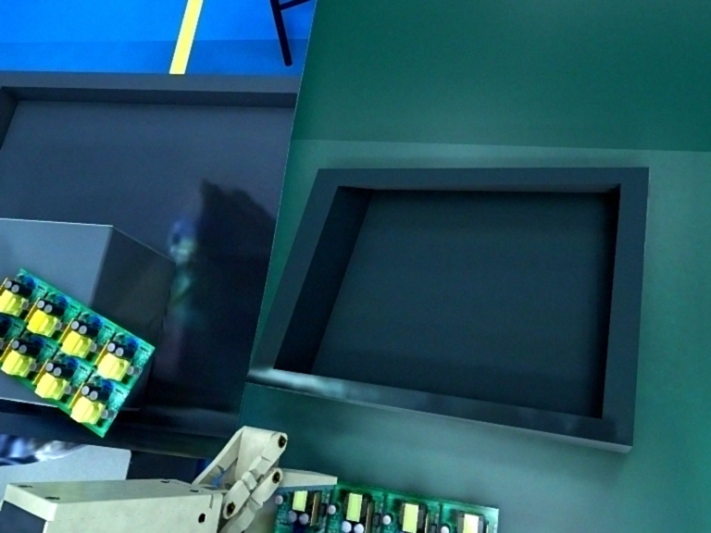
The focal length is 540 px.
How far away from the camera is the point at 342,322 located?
1.373ft

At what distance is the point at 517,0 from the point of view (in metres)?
0.473

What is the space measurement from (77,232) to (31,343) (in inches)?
3.94

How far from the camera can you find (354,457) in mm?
392

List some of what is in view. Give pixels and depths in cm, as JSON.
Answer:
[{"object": "circuit board", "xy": [97, 330], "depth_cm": 43.4}, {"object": "black tray", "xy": [501, 270], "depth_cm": 40.6}]

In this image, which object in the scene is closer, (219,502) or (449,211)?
(219,502)

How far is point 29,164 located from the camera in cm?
63.4

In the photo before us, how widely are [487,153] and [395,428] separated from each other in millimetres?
230

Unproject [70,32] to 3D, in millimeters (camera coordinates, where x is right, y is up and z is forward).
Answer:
(-828, 680, 1560)

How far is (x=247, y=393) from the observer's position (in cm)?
42.2

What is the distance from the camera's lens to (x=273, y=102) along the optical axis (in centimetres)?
58.6

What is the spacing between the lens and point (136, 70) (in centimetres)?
147.2

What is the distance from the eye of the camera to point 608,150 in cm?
41.9

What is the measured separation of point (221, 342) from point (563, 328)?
325 mm

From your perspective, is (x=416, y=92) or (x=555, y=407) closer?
(x=555, y=407)

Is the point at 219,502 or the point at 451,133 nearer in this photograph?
the point at 219,502

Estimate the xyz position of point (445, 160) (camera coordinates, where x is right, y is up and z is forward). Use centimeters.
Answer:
(7.5, 8.8, 44.3)

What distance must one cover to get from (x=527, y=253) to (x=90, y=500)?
1.057ft
